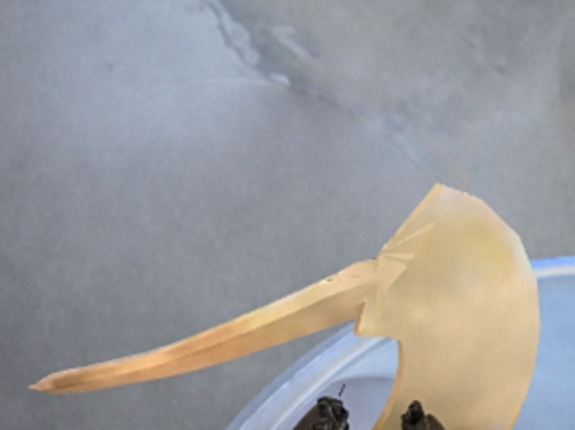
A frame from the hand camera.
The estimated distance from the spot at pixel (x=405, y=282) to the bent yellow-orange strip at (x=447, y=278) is 0.2 inches.
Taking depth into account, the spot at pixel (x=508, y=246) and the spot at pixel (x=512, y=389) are 1.0 inches apart.
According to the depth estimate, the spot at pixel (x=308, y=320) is 3.3 inches from the camera.
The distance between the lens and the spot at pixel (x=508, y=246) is 3.1 inches.
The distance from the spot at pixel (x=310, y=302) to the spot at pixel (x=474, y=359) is 1.0 inches.
